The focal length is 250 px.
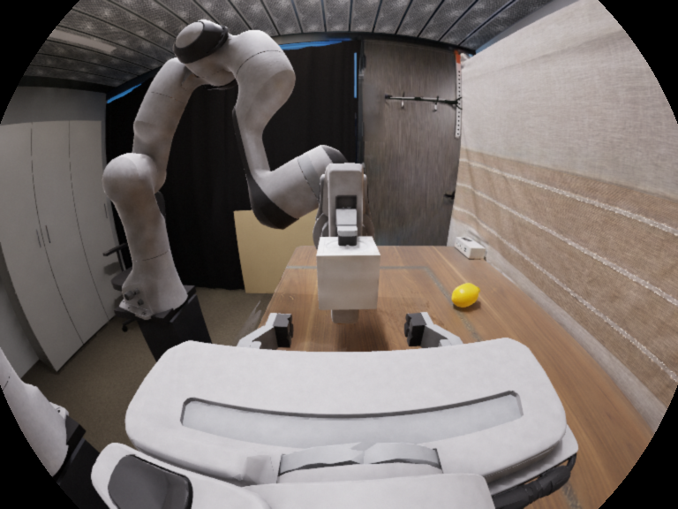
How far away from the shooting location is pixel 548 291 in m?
0.500

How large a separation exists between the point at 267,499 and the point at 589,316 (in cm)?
66.1

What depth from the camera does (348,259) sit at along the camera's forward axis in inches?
8.09

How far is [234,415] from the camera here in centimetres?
7.9

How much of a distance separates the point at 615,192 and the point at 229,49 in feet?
2.691

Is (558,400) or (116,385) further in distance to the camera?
(116,385)

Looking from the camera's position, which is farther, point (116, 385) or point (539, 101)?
point (116, 385)

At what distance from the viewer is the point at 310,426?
0.078 m

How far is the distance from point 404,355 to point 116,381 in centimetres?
203.3

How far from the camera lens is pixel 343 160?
0.377 meters

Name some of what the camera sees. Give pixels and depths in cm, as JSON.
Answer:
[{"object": "small white block", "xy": [359, 269], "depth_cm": 20.9}, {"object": "white power outlet box", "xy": [474, 247], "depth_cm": 83.9}, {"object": "yellow lemon", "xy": [466, 291], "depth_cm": 54.1}]

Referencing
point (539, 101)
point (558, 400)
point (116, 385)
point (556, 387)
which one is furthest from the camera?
point (116, 385)

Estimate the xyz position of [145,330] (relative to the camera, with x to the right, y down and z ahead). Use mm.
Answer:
(-527, 207, 516)

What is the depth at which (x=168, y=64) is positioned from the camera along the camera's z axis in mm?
347

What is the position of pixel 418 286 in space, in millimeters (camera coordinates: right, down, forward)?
(222, 90, 676)

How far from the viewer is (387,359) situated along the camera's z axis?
109 millimetres

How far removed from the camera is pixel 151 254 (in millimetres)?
470

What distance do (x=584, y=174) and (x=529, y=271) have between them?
33.4 centimetres
